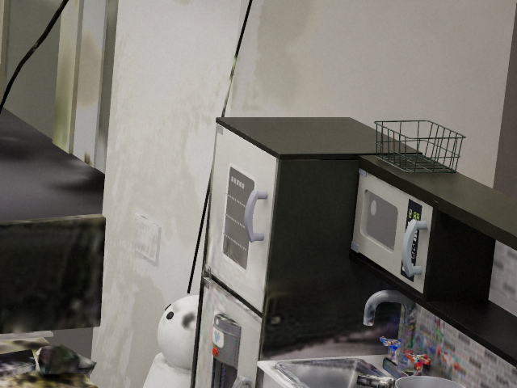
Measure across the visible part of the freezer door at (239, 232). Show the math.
True size ≈ 28.2 cm
Edges: (234, 291), (248, 141)
Size in the image = √((248 - 234)² + (291 - 141)²) = 151 px
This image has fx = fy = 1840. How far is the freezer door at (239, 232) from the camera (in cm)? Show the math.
Depth = focal length × true size / size in the image = 1840 × 28.2 / 151 = 343.6 cm
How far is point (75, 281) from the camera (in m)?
4.974
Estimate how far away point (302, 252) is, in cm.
327.0
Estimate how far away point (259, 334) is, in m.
3.296
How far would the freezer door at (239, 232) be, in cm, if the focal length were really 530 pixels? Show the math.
Depth = focal length × true size / size in the image = 530 × 28.2 / 151 = 99.0 cm
